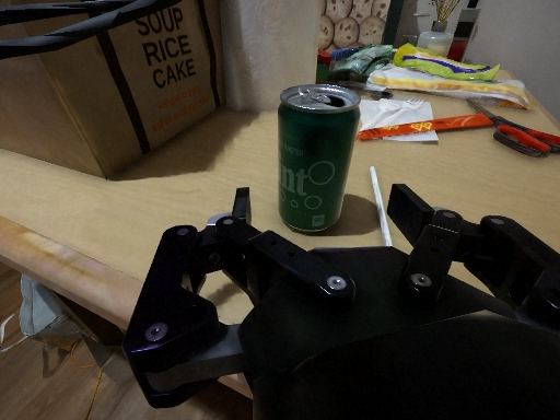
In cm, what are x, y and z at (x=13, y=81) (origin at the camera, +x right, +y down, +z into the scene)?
(-23.7, -11.5, 23.4)

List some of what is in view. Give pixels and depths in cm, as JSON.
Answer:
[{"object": "white straw", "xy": [375, 184], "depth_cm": 27.2}, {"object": "white napkin", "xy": [364, 109], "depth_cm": 44.9}, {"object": "yellow plastic pack", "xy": [413, 56], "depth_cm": 56.3}, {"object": "green can", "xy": [313, 155], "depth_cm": 17.4}, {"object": "reed diffuser", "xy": [439, 42], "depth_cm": 60.7}, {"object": "green pack", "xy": [346, 68], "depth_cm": 58.1}]

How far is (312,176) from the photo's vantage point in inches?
7.26

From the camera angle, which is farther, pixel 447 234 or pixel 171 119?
pixel 171 119

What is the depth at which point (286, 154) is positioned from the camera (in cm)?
18.5

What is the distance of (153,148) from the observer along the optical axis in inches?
13.16

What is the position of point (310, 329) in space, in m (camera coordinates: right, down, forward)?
(0.008, 0.032, 0.071)

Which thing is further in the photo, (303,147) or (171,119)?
(171,119)

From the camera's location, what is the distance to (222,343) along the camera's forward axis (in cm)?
7.4

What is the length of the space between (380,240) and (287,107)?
131 millimetres

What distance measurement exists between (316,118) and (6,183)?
0.338m

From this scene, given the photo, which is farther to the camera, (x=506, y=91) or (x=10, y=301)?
(x=10, y=301)

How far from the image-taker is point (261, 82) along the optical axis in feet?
1.361

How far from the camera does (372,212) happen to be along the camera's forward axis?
9.72 inches

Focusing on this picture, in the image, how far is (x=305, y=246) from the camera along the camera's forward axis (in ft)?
0.702

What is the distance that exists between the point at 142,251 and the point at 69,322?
34.49 inches

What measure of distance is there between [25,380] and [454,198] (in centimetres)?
122.0

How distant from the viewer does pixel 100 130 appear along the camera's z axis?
26.1 centimetres
